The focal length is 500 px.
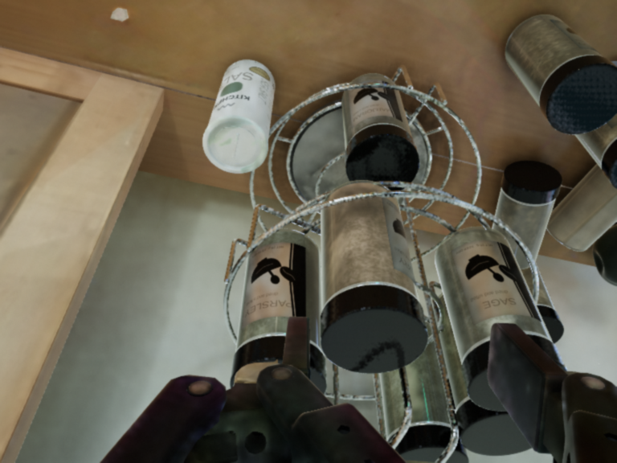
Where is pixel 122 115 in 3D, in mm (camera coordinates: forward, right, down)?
(343, -128, -80)

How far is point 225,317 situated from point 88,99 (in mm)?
184

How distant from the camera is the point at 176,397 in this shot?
0.107 metres

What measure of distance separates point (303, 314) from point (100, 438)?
0.504 feet

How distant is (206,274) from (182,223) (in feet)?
0.214

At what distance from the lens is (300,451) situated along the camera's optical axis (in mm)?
92

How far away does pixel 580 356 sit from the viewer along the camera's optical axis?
45.6cm

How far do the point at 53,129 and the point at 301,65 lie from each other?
0.175 meters

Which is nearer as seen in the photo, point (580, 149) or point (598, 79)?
point (598, 79)

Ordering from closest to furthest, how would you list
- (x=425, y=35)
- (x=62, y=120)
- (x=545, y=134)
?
(x=62, y=120) < (x=425, y=35) < (x=545, y=134)

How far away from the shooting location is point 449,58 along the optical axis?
14.32 inches

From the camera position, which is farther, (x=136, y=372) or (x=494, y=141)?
(x=494, y=141)

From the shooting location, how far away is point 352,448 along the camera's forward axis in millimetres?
83

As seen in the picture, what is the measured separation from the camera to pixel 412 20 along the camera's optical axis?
1.137 ft

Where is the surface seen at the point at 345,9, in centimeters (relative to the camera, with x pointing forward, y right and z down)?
(34.2, 2.6, -15.2)

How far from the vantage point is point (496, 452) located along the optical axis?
266mm

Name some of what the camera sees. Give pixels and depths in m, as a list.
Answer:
- white patterned shaker [250, 98]: 0.321 m

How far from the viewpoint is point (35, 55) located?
36.4 centimetres
